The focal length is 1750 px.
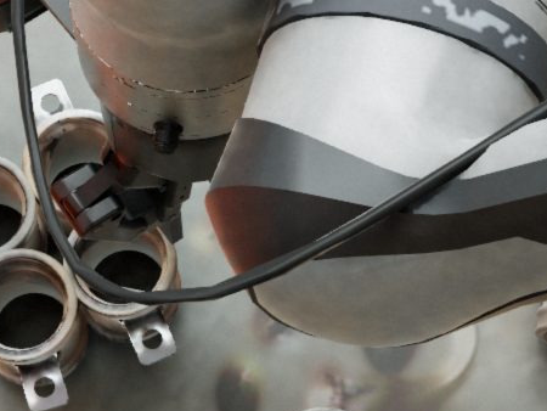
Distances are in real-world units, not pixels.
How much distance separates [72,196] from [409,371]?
0.263 meters

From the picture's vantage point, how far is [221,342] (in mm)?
954

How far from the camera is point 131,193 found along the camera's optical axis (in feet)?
2.680

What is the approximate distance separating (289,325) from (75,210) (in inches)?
8.68

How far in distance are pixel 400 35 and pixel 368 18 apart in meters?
0.012

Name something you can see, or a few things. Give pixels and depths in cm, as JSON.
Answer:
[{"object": "head tube", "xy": [69, 348], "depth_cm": 91.6}]

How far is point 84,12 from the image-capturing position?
2.073 feet

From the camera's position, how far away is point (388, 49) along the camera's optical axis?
0.536 meters

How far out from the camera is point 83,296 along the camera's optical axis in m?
0.879

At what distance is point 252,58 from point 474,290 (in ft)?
0.489

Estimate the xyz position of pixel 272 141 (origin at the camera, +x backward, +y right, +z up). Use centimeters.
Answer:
(-53.5, 0.0, 1.9)

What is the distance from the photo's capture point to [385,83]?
53.2 cm

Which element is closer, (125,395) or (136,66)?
(136,66)

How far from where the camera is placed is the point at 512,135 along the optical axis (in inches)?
19.57

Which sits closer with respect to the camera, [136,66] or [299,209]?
[299,209]

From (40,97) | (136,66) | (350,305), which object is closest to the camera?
(350,305)

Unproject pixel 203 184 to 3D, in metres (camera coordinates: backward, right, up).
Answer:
(-0.978, -0.039, 0.012)

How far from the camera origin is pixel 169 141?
2.177 ft
